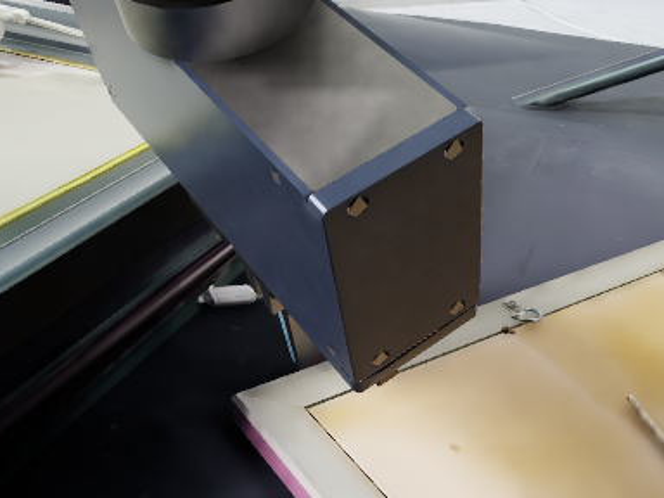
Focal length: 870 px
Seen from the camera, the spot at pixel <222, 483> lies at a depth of 0.31 m.
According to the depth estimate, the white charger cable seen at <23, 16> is 0.43 m from the camera.
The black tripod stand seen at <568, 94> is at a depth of 0.66 m.
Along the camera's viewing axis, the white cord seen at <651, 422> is 0.32 m out.
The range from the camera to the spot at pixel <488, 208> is 0.51 m.
